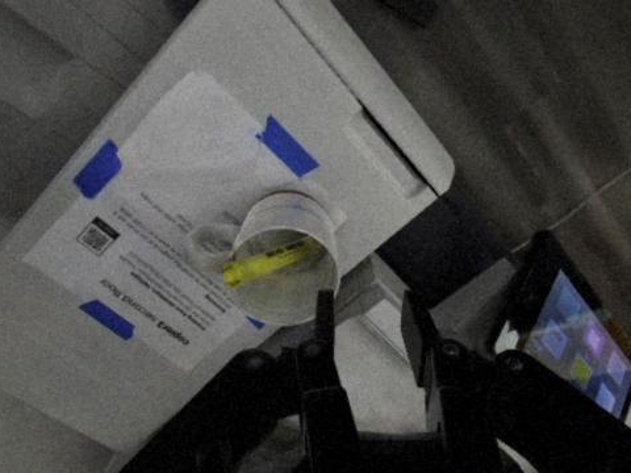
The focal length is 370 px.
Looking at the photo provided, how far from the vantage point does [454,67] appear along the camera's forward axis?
4.053 ft

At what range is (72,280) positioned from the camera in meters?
0.407

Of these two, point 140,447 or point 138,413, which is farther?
point 140,447

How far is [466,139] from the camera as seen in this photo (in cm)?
133.3

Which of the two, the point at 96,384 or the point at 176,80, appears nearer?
the point at 176,80

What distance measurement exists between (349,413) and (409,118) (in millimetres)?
330

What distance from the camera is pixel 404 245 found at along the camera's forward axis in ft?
1.835

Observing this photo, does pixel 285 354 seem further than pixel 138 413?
No

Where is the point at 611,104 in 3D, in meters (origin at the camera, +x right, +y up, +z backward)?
(1.067, 0.475, -1.286)

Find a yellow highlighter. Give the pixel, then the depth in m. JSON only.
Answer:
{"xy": [299, 247], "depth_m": 0.332}

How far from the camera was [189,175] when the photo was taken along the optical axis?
1.184 ft

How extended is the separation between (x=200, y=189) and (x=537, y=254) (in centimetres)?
38.8

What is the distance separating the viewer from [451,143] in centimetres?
133.8

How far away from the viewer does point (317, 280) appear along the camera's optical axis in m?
0.334

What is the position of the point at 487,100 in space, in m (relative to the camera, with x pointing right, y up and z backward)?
(0.607, 0.480, -1.278)

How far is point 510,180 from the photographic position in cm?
139.6

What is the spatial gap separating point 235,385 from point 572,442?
3.65 inches

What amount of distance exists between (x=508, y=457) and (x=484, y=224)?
372mm
